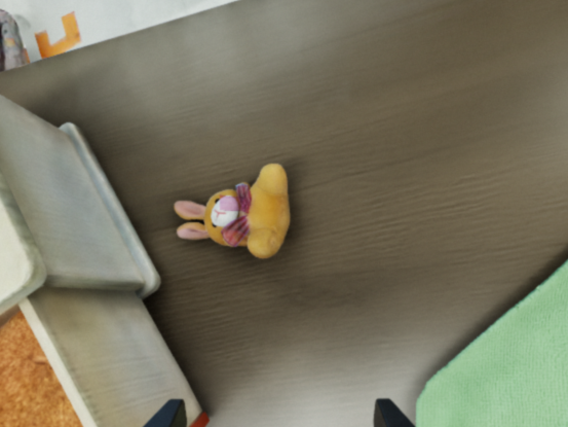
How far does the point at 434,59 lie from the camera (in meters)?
0.265

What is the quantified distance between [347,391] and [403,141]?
166mm

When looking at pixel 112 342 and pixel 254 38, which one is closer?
pixel 112 342

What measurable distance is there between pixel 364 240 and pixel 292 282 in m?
0.055

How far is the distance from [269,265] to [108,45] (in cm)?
22.3

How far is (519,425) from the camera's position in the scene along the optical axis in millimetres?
203

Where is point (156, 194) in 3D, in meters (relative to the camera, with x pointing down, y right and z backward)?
(-0.012, -0.094, -0.282)

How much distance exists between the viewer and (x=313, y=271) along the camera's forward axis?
24.9 cm

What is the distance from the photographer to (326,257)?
0.250m

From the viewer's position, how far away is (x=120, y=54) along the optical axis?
1.030 ft

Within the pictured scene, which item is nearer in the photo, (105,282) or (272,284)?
(105,282)

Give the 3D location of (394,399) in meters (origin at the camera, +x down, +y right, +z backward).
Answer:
(0.114, 0.068, -0.223)

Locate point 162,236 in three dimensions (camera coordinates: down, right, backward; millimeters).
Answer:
(17, -87, -274)

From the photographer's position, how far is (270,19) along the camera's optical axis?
0.295 metres

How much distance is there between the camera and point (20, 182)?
0.201 meters

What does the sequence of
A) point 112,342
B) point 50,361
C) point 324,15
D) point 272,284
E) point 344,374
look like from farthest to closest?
point 324,15, point 272,284, point 344,374, point 112,342, point 50,361

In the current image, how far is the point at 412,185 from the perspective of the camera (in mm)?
249

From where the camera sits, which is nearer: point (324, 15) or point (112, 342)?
point (112, 342)

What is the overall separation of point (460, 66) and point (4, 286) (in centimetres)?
28.7

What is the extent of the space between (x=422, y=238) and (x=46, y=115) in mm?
304

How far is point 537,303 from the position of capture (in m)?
0.210

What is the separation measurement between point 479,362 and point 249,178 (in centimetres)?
18.5

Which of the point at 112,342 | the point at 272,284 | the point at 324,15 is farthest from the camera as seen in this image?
the point at 324,15
